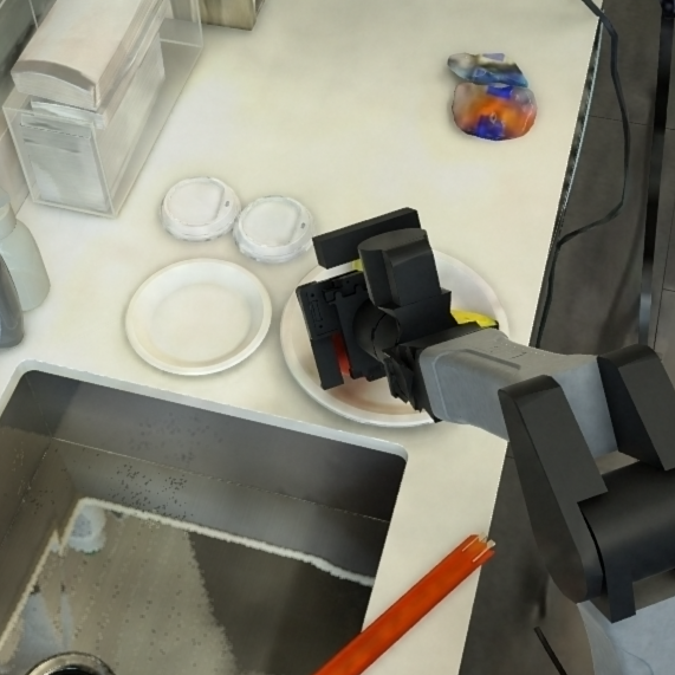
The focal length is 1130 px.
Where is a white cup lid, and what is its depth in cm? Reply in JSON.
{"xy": [190, 211], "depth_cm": 125.7}
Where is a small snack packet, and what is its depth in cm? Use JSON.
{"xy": [516, 104], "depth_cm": 132.8}
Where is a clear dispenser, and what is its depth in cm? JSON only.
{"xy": [121, 150], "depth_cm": 124.8}
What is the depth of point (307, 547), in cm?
120.7
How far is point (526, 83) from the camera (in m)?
1.358
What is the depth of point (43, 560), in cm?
121.8
